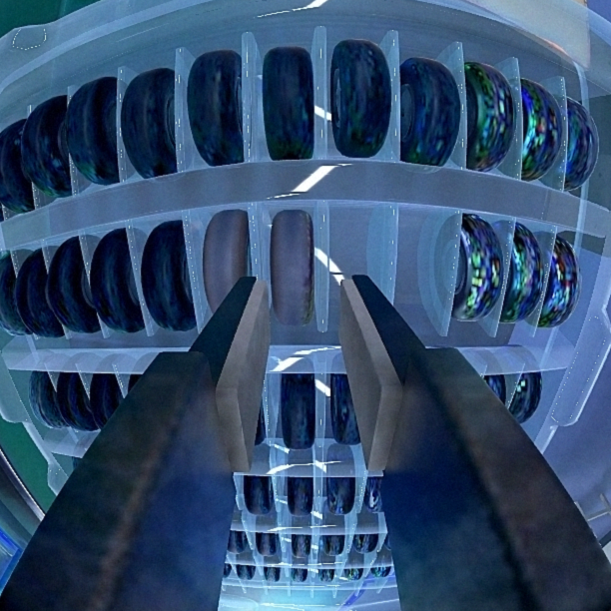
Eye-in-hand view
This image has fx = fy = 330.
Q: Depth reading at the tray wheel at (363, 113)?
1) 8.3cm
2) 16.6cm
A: 1)
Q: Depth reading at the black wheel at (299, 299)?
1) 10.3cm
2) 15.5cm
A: 1)
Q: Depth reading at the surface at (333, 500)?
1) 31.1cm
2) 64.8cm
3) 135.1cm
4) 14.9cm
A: 4)
